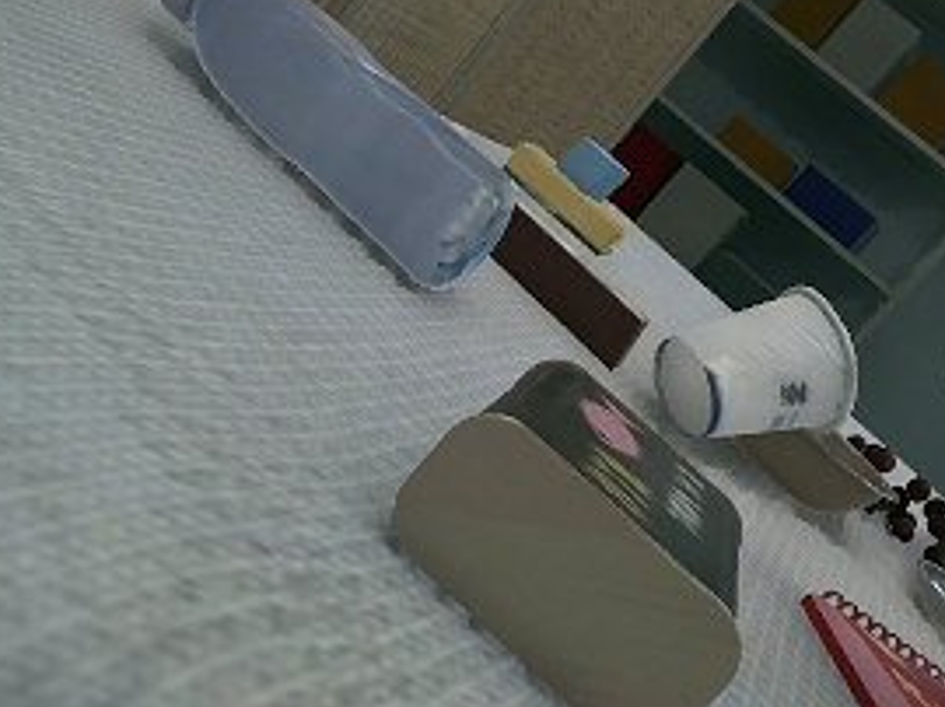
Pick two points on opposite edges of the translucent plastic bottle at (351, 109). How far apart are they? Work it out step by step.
Physical span ≈ 5.5 cm
Edges: (297, 167), (388, 70)
Span in pixels = √((388 - 297)² + (167 - 70)²) = 133 px
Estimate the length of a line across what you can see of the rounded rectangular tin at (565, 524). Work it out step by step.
Physical span ≈ 8.2 cm
Edges: (457, 424), (732, 678)
Span in pixels = √((732 - 457)² + (678 - 424)²) = 374 px
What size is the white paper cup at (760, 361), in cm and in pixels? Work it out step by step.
Physical span ≈ 10.1 cm
Edges: (655, 365), (857, 358)
Span in pixels = √((857 - 655)² + (365 - 358)²) = 202 px
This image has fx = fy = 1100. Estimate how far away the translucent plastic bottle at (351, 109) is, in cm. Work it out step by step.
Distance from the camera = focal length · physical span / span in pixels = 1100 · 5.5 / 133 = 45.5 cm
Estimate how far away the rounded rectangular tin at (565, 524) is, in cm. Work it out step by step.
Distance from the camera = focal length · physical span / span in pixels = 1100 · 8.2 / 374 = 24.1 cm
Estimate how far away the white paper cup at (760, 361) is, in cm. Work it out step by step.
Distance from the camera = focal length · physical span / span in pixels = 1100 · 10.1 / 202 = 55.0 cm
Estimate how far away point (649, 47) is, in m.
1.745
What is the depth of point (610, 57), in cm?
169.1
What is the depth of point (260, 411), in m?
0.263
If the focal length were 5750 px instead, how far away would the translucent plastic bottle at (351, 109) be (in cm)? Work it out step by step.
Distance from the camera = focal length · physical span / span in pixels = 5750 · 5.5 / 133 = 237.8 cm
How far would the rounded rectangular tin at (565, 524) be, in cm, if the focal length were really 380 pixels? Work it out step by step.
Distance from the camera = focal length · physical span / span in pixels = 380 · 8.2 / 374 = 8.3 cm
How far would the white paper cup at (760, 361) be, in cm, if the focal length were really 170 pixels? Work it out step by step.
Distance from the camera = focal length · physical span / span in pixels = 170 · 10.1 / 202 = 8.5 cm
